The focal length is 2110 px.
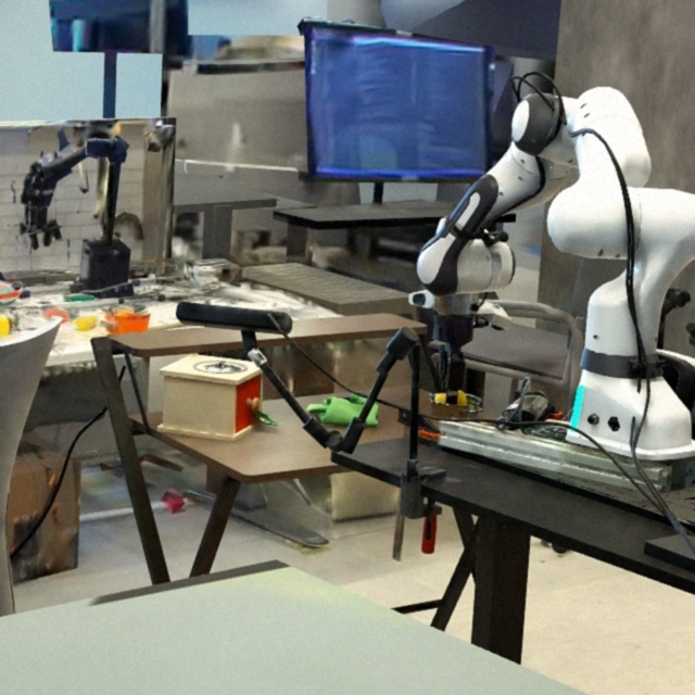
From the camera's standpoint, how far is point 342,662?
258.9 cm

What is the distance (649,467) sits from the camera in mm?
3162

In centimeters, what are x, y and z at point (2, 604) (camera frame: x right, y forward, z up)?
(-55.0, 336.5, -40.9)

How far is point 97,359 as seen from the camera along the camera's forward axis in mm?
3849

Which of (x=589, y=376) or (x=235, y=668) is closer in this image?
(x=235, y=668)

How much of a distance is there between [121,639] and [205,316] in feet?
2.285

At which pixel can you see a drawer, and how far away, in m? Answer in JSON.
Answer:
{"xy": [244, 400], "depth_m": 3.728}

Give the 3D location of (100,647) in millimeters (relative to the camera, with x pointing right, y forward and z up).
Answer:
(-303, 2593, -369)

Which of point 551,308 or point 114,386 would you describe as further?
point 551,308

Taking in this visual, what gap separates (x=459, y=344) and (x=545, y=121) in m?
0.594

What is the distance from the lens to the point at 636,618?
5047mm

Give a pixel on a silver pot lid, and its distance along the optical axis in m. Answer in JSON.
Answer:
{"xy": [230, 369], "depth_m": 3.729}

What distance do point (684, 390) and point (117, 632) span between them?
3.760 ft

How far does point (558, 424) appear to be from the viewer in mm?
3164

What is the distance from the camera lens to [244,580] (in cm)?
287.4

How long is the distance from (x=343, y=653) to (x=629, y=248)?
0.876 metres

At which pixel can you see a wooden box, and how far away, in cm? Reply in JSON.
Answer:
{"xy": [197, 412], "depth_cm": 370.4}

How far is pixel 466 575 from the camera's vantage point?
4043 millimetres

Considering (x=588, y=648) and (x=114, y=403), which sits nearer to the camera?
(x=114, y=403)

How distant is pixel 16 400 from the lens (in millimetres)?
3207
